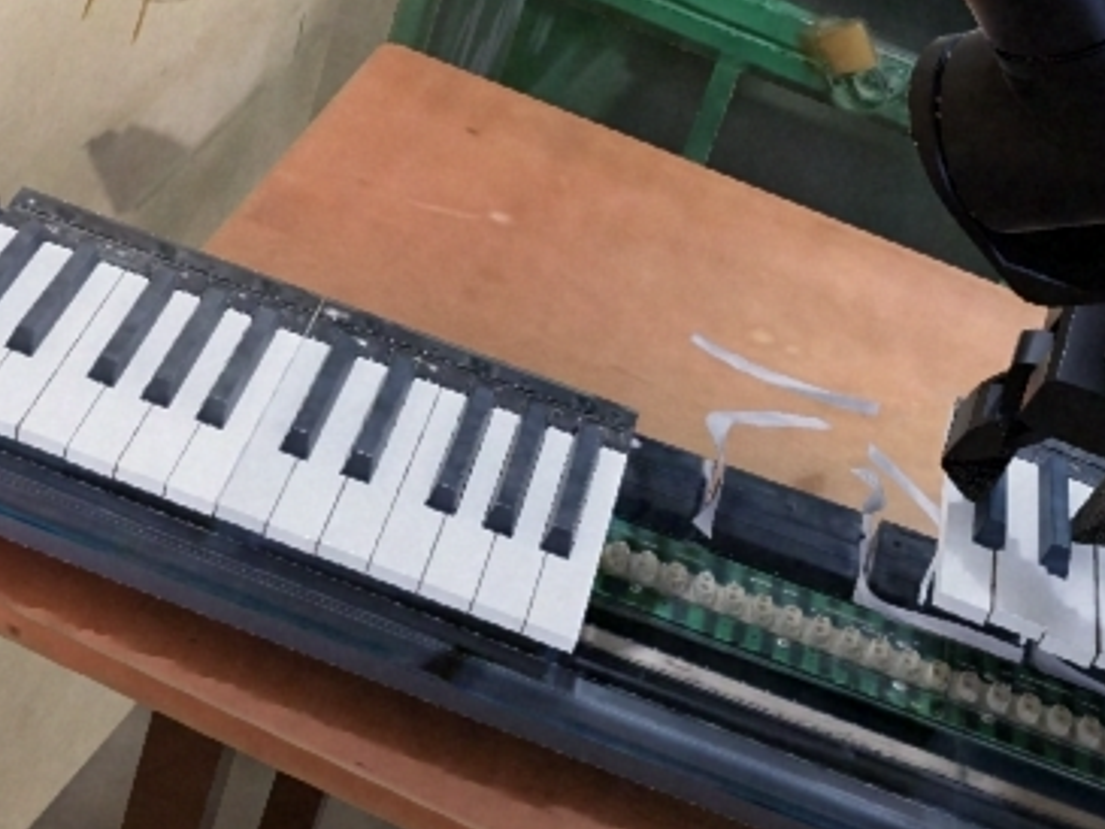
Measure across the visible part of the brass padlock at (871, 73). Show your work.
Actual size: about 6.6 cm
Opposite edges: (838, 24), (893, 105)
Apparent size = sqrt((893 - 838)^2 + (105 - 24)^2) = 98 px
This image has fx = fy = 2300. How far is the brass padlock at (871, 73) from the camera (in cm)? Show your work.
Distance from the camera = focal length * actual size / apparent size = 2300 * 6.6 / 98 = 154.9 cm
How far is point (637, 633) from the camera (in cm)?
104.9
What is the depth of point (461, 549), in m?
1.015
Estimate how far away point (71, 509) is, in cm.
102.7
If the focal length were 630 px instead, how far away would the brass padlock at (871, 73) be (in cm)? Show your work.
Distance from the camera = focal length * actual size / apparent size = 630 * 6.6 / 98 = 42.4 cm
